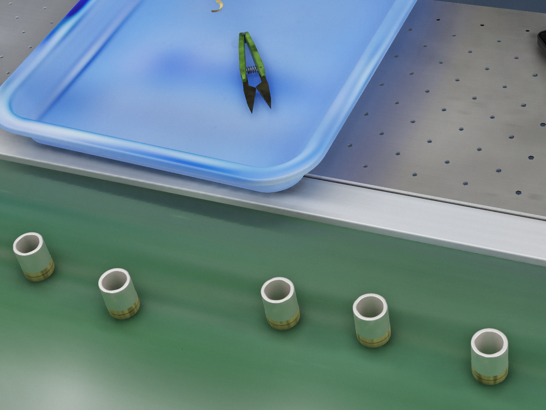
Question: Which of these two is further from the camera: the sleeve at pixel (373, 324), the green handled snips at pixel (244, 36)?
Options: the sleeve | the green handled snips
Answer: the green handled snips

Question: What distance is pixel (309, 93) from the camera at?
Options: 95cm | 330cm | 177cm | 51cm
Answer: 95cm

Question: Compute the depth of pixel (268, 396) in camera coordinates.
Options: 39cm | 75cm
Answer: 75cm

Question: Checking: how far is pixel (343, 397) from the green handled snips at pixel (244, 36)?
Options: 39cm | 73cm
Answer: 39cm

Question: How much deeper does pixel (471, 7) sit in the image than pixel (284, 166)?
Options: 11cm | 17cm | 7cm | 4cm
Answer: 17cm

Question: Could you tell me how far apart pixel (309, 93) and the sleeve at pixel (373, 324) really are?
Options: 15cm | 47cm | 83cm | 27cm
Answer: 27cm

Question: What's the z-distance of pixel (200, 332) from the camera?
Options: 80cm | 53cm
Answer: 80cm

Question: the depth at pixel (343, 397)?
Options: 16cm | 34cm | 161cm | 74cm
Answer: 74cm

